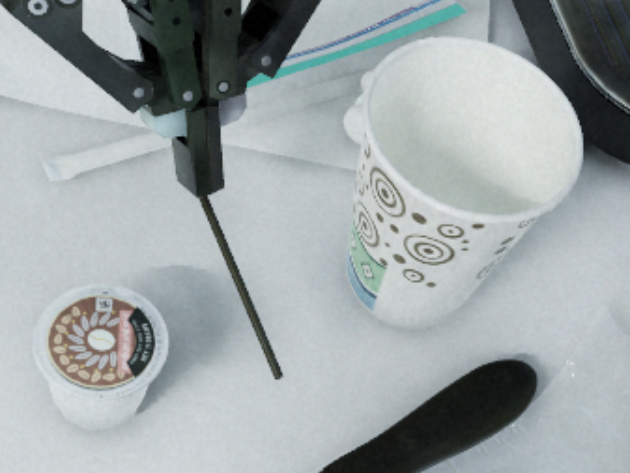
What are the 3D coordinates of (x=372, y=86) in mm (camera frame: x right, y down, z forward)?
(22, -57, 449)

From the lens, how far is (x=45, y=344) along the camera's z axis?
44.5cm

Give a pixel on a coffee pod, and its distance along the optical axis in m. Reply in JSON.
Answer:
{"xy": [77, 337], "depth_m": 0.449}

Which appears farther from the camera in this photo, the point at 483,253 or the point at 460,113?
the point at 460,113

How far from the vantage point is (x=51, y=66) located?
56.9 centimetres

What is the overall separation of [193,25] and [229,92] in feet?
0.09

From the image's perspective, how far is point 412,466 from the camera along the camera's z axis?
0.46 m

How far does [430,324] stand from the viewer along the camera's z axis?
1.727 ft

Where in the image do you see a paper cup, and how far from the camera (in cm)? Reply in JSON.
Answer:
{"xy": [445, 114], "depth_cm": 50.3}

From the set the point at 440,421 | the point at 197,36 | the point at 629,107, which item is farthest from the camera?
the point at 629,107

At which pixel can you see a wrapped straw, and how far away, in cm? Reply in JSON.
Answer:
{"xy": [71, 163], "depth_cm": 53.9}

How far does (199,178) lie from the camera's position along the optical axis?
44.9 centimetres

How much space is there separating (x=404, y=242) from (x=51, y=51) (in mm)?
216

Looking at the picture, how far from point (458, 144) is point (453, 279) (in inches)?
2.68

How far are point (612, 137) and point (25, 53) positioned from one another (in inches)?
11.47

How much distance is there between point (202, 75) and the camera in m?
0.43

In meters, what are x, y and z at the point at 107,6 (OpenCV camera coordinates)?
(-0.103, -0.115, 0.594)

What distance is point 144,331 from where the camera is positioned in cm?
45.6

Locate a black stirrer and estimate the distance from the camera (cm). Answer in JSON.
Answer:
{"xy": [242, 294], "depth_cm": 45.2}

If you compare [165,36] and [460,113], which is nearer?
[165,36]

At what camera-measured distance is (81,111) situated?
559 mm
